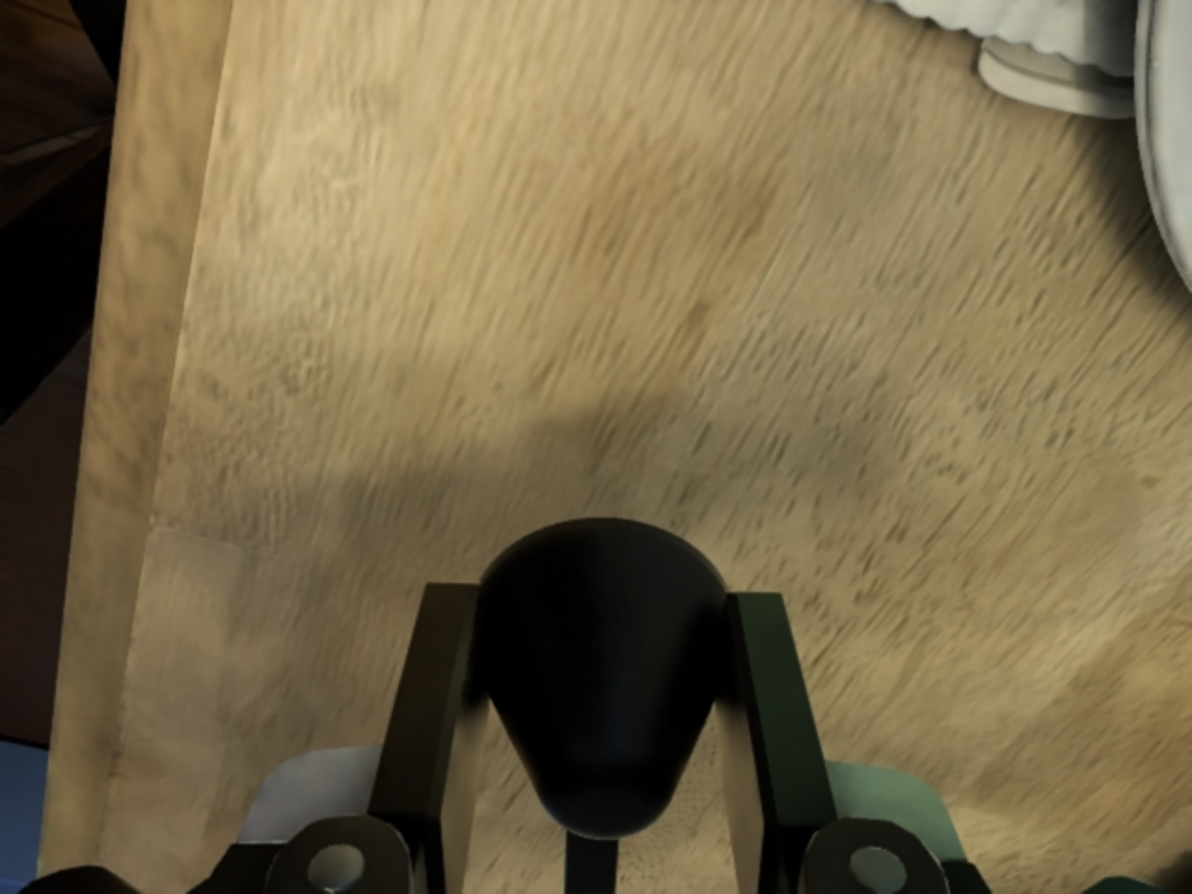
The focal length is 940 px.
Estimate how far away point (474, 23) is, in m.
0.15
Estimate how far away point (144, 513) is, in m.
0.20
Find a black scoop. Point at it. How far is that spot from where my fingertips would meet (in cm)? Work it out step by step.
Where the fingertips would meet: at (602, 640), depth ≈ 12.3 cm
Black scoop: at (587, 704), depth ≈ 10.2 cm
Forward = object depth − fingertip depth = 10.2 − 12.3 = -2.1 cm
Right of the fingertips ≈ -0.2 cm
Down from the fingertips ≈ 0.3 cm
Straight-line distance = √(forward² + right² + down²) = √((-2.1)² + (-0.2)² + 0.3²) = 2.1 cm
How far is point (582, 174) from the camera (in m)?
0.16
